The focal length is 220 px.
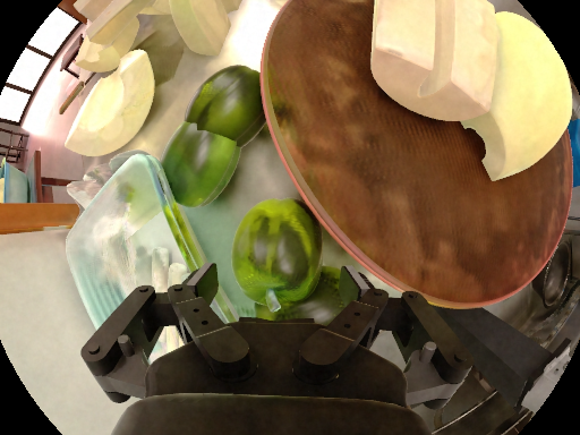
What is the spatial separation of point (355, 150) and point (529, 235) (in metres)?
0.236

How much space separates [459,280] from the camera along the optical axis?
154 mm

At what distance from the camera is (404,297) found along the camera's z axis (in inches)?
3.65

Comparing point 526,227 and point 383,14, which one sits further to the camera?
point 526,227

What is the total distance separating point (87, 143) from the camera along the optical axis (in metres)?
0.221

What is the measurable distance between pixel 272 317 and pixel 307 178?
0.397 feet

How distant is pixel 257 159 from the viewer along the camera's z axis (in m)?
0.256

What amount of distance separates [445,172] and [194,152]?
22.9 cm

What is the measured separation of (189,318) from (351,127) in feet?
0.560

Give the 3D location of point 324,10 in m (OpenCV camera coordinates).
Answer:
(0.038, -0.229, 0.160)

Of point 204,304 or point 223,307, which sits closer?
point 204,304

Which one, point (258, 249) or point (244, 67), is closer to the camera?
point (258, 249)

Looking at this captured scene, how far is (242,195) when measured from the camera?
0.259 m

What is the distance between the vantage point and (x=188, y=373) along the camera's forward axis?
48 mm

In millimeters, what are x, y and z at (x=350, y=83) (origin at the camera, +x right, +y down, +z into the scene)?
(54, -119, 161)

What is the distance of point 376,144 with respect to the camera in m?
0.161

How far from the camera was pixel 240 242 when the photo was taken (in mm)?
167
